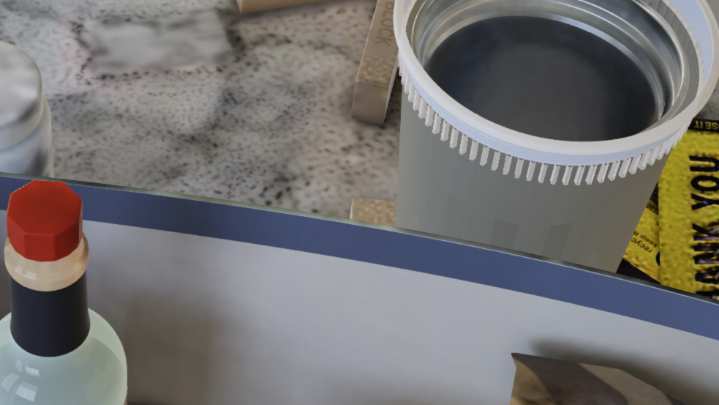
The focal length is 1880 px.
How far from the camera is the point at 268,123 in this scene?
82.2cm

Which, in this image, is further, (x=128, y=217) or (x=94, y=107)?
(x=94, y=107)

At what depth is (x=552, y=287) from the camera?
2.109 ft

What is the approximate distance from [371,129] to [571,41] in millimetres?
138

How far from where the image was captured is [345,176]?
807 millimetres

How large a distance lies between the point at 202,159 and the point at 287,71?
0.07m

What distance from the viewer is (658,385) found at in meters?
0.67

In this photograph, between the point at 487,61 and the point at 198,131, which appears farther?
the point at 198,131

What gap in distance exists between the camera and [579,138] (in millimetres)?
741

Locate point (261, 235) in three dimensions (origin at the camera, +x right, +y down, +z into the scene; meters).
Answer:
(-0.034, 0.011, 0.646)

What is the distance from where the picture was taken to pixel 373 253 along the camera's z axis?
0.65 m

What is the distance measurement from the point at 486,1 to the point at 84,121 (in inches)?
7.99

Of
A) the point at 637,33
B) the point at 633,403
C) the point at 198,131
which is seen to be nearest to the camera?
the point at 633,403

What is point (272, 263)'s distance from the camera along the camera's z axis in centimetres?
65.5

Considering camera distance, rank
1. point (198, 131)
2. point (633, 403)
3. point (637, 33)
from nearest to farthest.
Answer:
1. point (633, 403)
2. point (637, 33)
3. point (198, 131)

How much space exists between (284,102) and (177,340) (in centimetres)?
17.4

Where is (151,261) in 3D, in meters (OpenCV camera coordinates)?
(-0.073, 0.021, 0.661)

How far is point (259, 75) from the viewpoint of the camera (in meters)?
0.84

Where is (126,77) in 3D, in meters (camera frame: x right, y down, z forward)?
(-0.103, -0.055, 0.831)

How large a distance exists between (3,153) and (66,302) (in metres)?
0.14

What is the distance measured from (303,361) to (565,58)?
15.4cm

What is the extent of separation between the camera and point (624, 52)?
70.2 cm

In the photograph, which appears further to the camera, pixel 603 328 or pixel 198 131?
pixel 198 131
